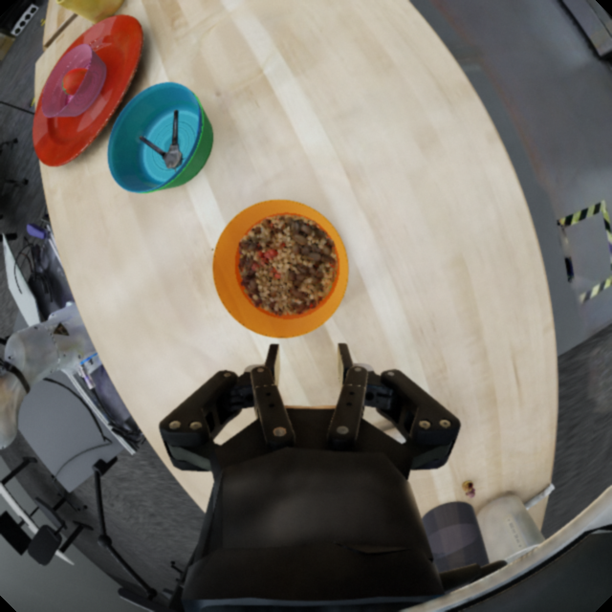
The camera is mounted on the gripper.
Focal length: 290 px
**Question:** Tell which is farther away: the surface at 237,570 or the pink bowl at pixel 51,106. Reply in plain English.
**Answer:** Ranking the surface at 237,570 and the pink bowl at pixel 51,106 by depth, the farther comes out as the pink bowl at pixel 51,106.

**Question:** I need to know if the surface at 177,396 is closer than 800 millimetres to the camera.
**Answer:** Yes.

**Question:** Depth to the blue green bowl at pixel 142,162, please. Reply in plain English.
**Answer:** The blue green bowl at pixel 142,162 sits 270 millimetres from the camera.

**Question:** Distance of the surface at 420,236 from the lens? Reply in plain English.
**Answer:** Looking through the camera, the surface at 420,236 is about 260 millimetres away.

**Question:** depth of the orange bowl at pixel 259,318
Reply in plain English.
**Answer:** The orange bowl at pixel 259,318 appears at a camera distance of 275 millimetres.

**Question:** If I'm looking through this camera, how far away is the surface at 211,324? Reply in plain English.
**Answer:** The distance from the camera to the surface at 211,324 comes out to 314 millimetres.

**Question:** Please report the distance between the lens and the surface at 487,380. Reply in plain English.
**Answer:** The distance between the lens and the surface at 487,380 is 282 millimetres.

